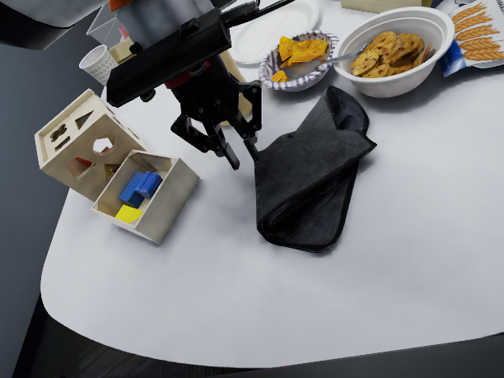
Operator: Does the black cloth at [322, 189] measure less than 7 cm from side to side?
a) No
b) Yes
Robot: a
Operator: From where the camera stands, is the black cloth at [322, 189] or the orange chip at [320, 48] closer?
a) the orange chip
b) the black cloth
Robot: b
Operator: Now determine: the paper cup at [102, 68] or the spotted oval food slice at [356, 68], which is farther from the camera?
a) the paper cup
b) the spotted oval food slice
Robot: a
